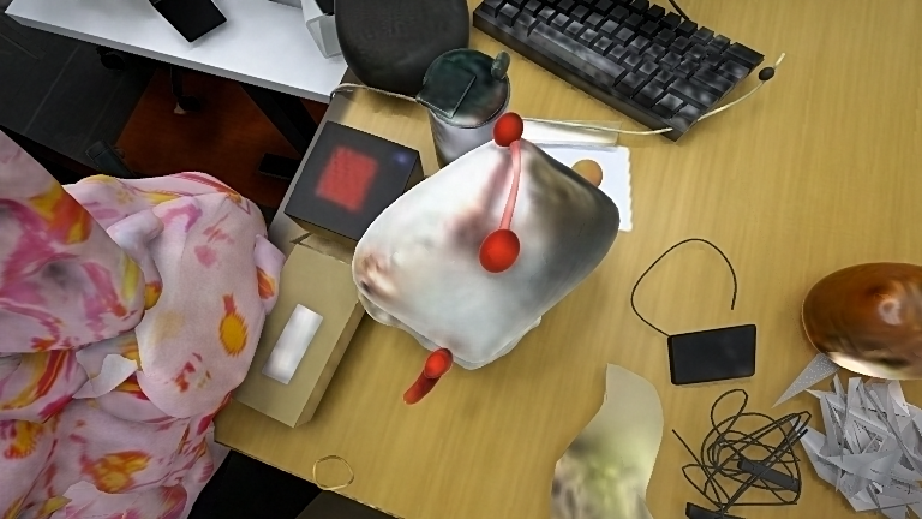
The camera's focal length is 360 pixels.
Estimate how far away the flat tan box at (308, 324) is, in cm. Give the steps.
True size ≈ 16.2 cm
Endpoints: (273, 417), (334, 257)
Size in the image = √((334 - 273)² + (417 - 257)²) = 171 px
Depth = focal length · true size / size in the image = 360 · 16.2 / 171 = 34.1 cm
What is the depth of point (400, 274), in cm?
23.0
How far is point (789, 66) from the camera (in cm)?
46.9
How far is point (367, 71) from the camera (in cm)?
41.9
